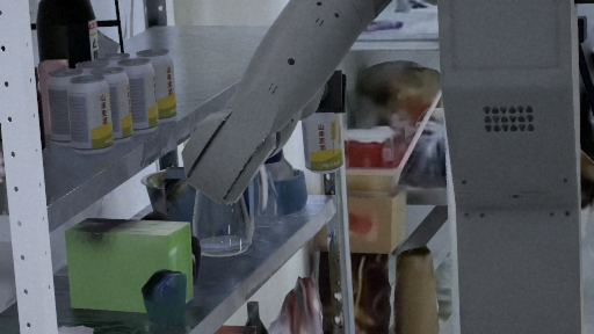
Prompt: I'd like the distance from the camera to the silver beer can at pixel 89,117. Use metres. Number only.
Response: 3.23

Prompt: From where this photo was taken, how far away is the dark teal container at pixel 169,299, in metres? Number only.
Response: 3.55

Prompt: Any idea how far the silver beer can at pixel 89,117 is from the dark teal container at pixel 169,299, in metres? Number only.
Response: 0.45

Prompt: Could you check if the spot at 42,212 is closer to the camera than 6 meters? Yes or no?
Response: yes

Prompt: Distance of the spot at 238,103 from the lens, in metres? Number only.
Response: 2.89

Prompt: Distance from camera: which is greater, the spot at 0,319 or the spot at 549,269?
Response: spot at 0,319

